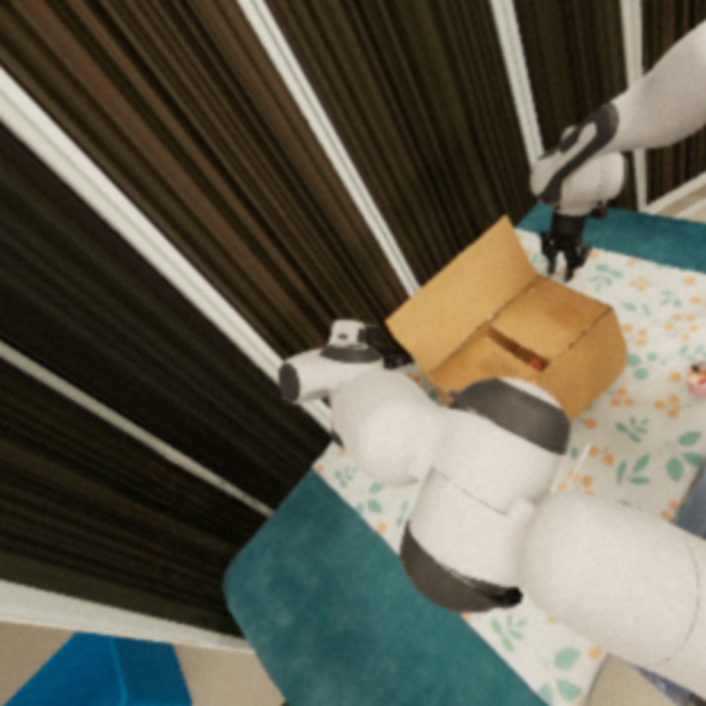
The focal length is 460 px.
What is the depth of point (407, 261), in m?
1.640
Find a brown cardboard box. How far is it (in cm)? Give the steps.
Pixel: (526, 305)
Endpoints: (441, 269), (582, 411)
Size in the image = sqrt((582 - 441)^2 + (411 - 269)^2) = 200 px
Real size: about 41.2 cm
Distance from the camera = focal length * real size / size in the image = 460 * 41.2 / 200 = 94.8 cm
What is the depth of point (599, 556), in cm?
32.7
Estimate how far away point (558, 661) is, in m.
0.741
